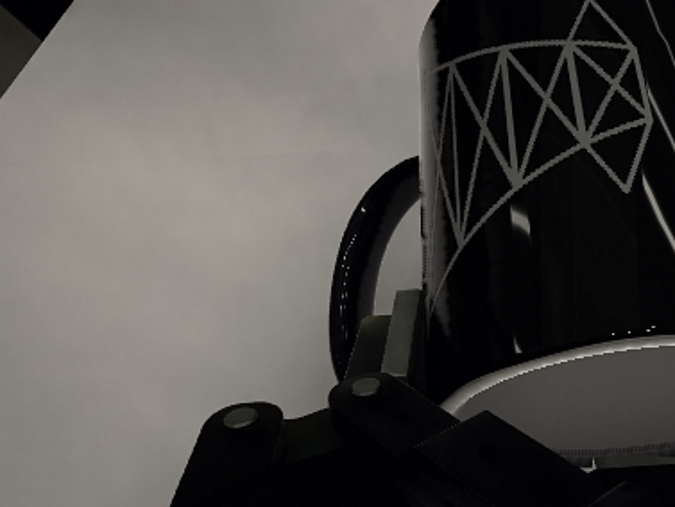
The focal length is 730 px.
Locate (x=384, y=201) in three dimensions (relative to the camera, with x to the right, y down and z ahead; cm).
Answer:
(1.4, -1.5, 21.2)

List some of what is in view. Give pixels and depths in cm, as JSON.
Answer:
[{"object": "black mug", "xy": [623, 332], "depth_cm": 10.4}]

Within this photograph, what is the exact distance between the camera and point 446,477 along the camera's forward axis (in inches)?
3.48

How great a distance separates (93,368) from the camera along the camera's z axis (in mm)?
292

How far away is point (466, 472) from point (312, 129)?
227 mm

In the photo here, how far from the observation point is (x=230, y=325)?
0.283m

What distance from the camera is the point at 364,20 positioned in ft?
1.018

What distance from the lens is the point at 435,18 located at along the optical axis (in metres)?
0.169

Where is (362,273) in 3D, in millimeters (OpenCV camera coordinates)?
(8, 6, 210)

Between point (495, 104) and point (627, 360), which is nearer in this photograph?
point (627, 360)

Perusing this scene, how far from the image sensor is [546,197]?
12.1 centimetres

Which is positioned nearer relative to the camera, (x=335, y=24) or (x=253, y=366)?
(x=253, y=366)

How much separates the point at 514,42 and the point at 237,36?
0.671ft

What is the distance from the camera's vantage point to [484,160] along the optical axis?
0.442 feet

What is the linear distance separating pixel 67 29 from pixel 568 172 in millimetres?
289

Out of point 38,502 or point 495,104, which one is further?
point 38,502

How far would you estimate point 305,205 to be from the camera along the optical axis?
0.290 metres

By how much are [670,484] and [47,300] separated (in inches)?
10.52
